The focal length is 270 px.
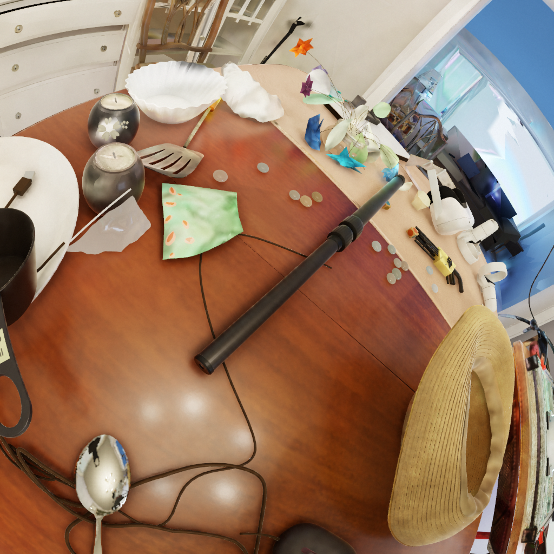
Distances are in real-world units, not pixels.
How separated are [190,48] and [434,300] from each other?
1.551 meters

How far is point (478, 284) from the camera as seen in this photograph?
0.655 m

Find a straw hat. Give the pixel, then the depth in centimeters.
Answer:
(465, 390), 21.2 centimeters

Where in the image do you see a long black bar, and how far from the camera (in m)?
[262,313], 0.242 m

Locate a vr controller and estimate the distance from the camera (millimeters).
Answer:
(485, 229), 610 millimeters

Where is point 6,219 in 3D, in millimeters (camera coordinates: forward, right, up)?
(128, -199, 42)

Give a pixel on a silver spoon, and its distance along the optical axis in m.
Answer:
[97, 458], 0.134 m

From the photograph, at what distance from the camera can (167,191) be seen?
0.261 meters

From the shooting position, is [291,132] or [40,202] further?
[291,132]

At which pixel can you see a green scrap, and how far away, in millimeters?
[189, 218], 255 millimeters

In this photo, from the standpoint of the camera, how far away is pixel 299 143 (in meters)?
0.461

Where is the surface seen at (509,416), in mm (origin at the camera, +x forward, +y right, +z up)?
(268, 352, -212)

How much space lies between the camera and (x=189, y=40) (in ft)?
3.242

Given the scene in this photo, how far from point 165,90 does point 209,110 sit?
8.7 centimetres

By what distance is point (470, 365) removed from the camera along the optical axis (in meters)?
0.228

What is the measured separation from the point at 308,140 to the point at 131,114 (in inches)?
12.94

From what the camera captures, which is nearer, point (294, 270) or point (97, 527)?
point (97, 527)

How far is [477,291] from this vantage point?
62.8 cm

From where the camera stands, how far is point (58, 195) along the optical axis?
19.6 centimetres

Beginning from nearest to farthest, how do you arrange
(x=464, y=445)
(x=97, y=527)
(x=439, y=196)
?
(x=97, y=527), (x=464, y=445), (x=439, y=196)

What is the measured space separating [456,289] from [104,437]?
2.224 ft

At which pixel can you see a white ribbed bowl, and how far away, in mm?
(180, 90), 355 mm

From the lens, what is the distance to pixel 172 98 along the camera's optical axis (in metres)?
0.352
